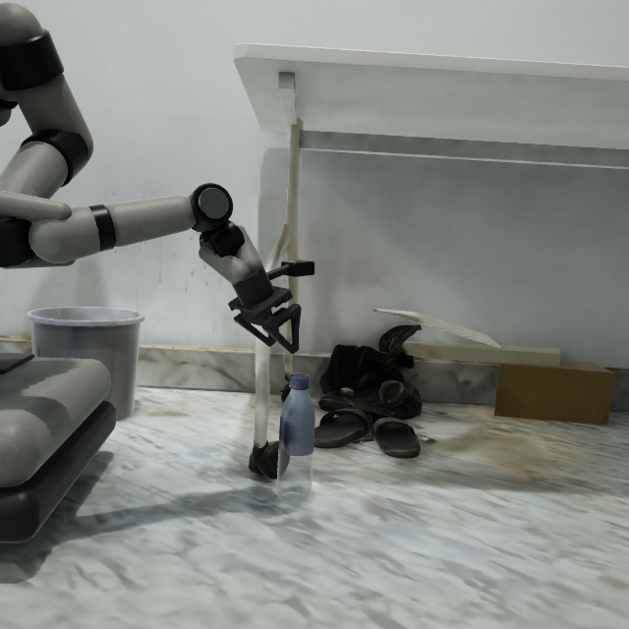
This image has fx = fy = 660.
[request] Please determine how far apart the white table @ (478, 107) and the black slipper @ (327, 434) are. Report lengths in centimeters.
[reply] about 76 cm
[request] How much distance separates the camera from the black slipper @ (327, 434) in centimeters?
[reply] about 146 cm
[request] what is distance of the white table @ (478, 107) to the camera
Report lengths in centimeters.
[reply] about 131 cm
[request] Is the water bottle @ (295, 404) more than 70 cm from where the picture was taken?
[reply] yes
